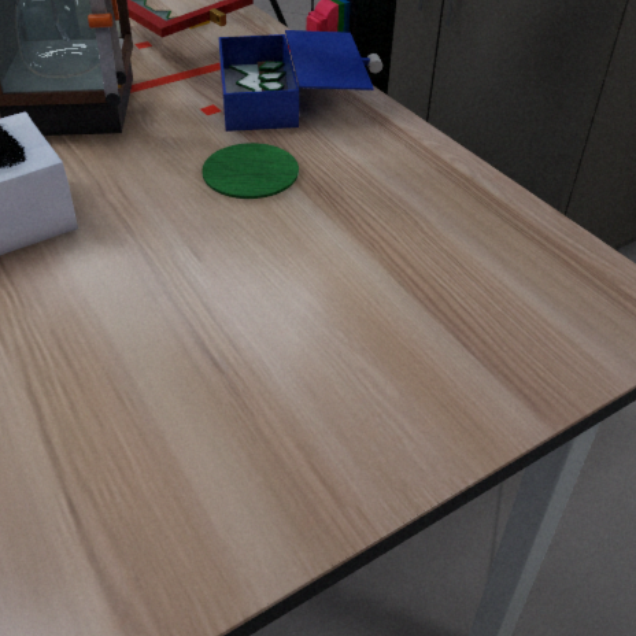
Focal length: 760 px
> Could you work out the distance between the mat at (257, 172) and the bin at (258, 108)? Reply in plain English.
About 9.8 cm.
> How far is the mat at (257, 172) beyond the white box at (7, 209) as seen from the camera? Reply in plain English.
The mat at (257, 172) is farther by 13.0 cm.
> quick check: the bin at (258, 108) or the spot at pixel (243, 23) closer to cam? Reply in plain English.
the bin at (258, 108)
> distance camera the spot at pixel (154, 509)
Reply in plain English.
51.0 cm.
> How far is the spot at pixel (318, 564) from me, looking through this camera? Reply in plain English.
Roughly 48.8 cm from the viewpoint.
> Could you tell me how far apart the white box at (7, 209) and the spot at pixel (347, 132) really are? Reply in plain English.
Around 39.2 cm, point to point.
